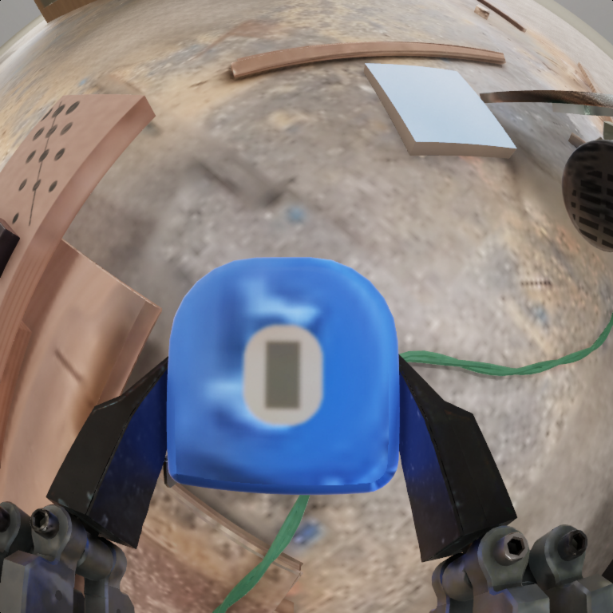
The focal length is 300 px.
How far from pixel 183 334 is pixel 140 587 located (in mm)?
197

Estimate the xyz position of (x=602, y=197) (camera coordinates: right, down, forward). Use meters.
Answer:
(0.211, -0.078, 0.127)

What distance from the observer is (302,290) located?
0.249ft

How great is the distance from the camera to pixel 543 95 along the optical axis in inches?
6.24

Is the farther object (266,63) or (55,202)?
(266,63)

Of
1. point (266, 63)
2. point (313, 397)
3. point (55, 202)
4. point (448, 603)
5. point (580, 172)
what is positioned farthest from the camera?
point (266, 63)

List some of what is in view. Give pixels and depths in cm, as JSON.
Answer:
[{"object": "white square panel", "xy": [449, 107], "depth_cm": 22.1}, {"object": "green cord", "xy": [538, 365], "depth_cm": 17.4}, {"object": "thin brown batten", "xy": [277, 58], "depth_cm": 24.6}, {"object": "blue tape measure", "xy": [266, 401], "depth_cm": 6.9}, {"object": "brown wooden plank", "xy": [72, 166], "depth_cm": 11.1}]

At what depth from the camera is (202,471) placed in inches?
2.54

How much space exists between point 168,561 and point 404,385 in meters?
0.177

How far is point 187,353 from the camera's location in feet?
0.236

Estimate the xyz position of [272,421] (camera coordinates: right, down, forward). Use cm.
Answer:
(-0.8, 2.8, 6.8)

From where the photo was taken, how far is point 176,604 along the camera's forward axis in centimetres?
10.9

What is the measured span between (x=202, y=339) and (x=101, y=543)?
0.056 meters

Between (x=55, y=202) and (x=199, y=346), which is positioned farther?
(x=55, y=202)

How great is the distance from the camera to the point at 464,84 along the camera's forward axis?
23.5cm

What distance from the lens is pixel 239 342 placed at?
0.073 metres

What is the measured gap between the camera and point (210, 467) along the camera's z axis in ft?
0.213
